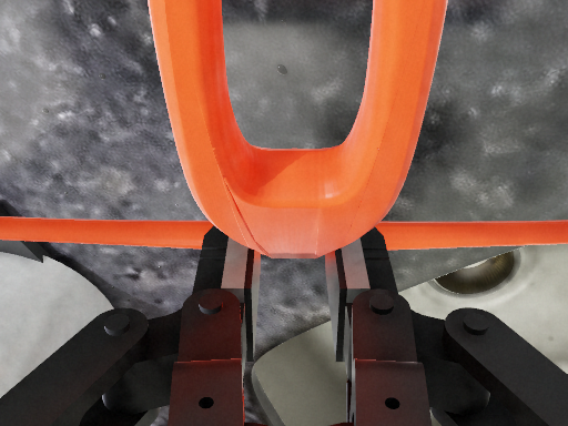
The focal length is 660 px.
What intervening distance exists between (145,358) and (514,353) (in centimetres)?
7.1

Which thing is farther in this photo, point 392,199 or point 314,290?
point 314,290

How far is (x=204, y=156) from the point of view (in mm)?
89

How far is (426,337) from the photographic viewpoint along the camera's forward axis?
0.444ft

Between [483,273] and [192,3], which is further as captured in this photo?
[483,273]

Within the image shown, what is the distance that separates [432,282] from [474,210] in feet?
1.16

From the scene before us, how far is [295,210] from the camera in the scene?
0.11 meters

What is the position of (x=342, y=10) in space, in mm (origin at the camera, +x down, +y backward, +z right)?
(-95, -307, 27)

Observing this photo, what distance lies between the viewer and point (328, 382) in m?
0.73

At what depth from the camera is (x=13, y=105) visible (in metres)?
0.35

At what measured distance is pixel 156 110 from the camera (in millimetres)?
346

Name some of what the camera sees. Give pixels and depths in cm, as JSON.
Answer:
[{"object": "orange squeegee", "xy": [353, 201], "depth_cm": 10.4}]

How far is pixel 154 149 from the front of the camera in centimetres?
36.1

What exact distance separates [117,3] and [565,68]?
0.715 ft

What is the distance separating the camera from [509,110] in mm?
335

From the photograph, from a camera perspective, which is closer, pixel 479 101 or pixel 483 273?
pixel 479 101

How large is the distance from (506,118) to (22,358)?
0.29 metres

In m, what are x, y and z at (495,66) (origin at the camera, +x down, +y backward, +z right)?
(-0.072, -0.320, 0.103)
